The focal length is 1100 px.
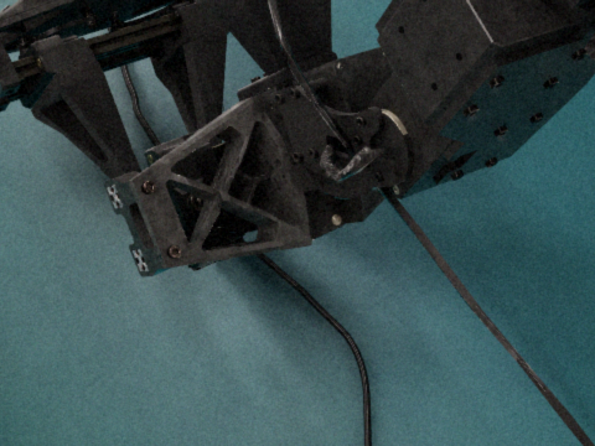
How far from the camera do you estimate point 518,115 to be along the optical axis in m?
0.352

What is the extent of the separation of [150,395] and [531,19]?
281mm

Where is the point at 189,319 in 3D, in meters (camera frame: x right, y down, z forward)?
(-0.053, 0.047, 0.543)

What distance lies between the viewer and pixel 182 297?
1.816ft

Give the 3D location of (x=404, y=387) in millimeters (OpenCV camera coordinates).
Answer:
(50, 77, 516)

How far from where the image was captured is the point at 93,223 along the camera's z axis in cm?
59.2

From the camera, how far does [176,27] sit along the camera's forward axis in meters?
0.606

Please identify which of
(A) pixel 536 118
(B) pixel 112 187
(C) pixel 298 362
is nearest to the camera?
(A) pixel 536 118

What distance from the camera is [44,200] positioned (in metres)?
0.604

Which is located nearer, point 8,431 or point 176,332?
point 8,431

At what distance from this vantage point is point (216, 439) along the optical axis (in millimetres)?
489

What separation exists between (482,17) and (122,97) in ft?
1.377

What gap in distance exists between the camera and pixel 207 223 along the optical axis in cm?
46.4

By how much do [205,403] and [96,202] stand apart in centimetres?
15.3

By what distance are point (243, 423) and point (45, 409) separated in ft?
0.293

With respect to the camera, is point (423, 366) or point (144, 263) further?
point (423, 366)

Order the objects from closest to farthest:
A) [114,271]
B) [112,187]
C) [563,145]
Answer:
[112,187], [114,271], [563,145]

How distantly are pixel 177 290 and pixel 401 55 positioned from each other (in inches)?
10.36

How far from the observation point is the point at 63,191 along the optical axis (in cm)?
61.0

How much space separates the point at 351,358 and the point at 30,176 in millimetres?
217

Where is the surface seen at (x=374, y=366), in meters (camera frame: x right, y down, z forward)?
(0.037, 0.068, 0.525)

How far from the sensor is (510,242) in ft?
1.956
